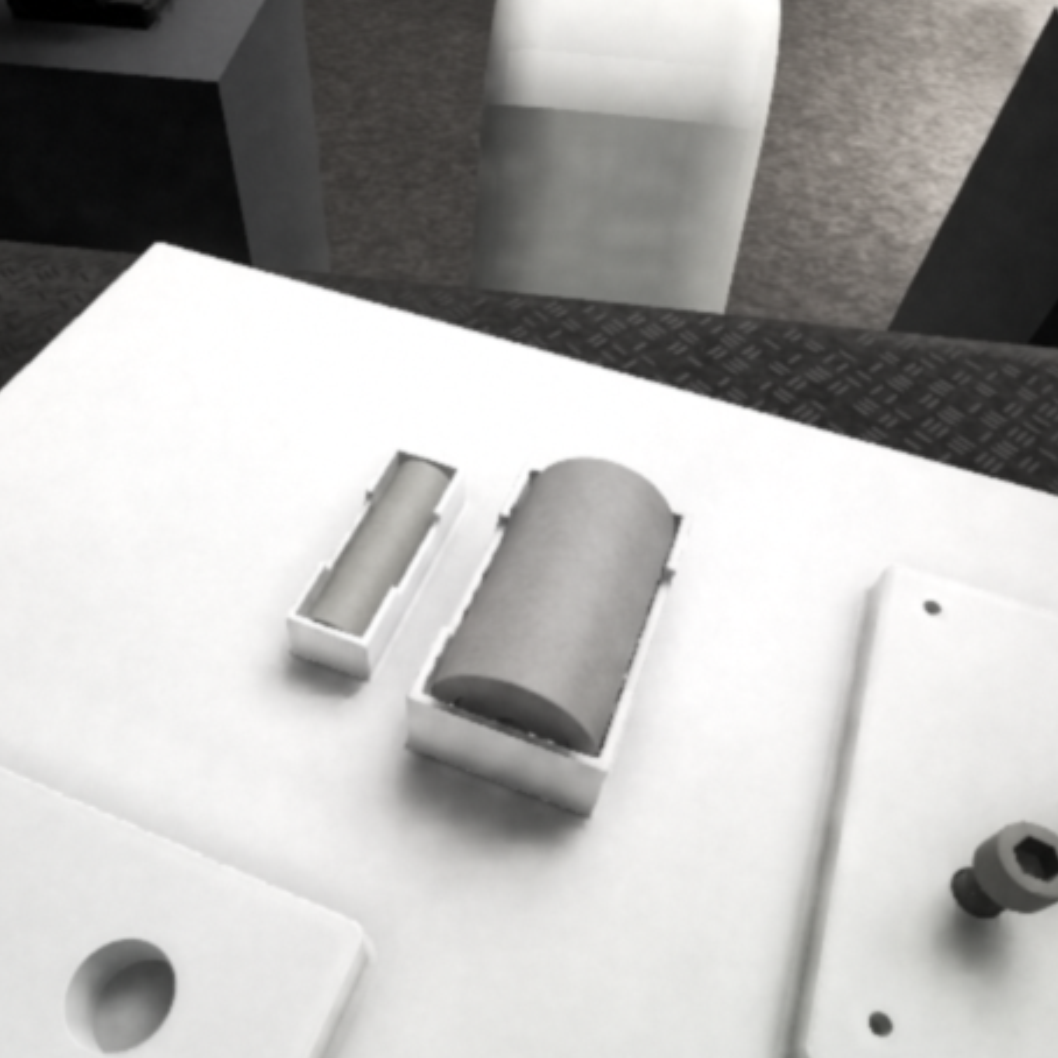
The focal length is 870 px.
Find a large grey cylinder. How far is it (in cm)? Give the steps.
Location: (541, 621)
Endpoints: (491, 567), (642, 624)
Size in the image = sqrt((642 - 491)^2 + (624 - 567)^2) = 161 px
True size ≈ 3.1 cm
Depth = focal length * true size / size in the image = 870 * 3.1 / 161 = 16.8 cm
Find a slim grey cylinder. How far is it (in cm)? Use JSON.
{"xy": [367, 588], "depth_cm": 18.1}
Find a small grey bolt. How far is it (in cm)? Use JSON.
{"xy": [1040, 858], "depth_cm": 14.3}
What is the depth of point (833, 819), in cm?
16.7
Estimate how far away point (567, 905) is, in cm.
16.0
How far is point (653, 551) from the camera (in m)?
0.173
